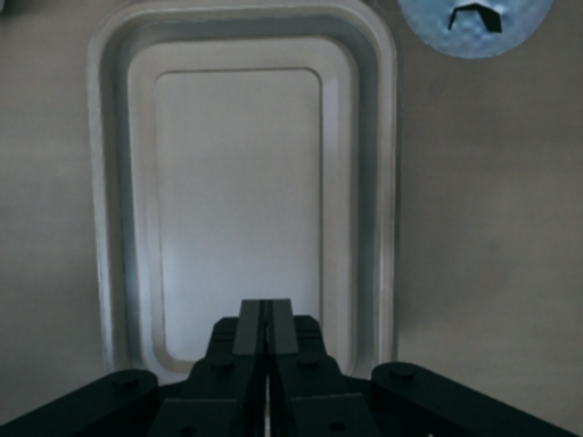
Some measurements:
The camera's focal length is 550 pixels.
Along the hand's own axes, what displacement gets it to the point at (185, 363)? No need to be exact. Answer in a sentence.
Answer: 4 cm left, 4 cm down and 7 cm forward to get there.
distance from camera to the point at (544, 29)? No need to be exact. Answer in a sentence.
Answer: Its depth is about 27 cm.
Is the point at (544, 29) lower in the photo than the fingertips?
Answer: No.
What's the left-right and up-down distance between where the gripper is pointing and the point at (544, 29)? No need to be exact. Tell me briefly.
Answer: 13 cm right and 10 cm up, then it's aligned.
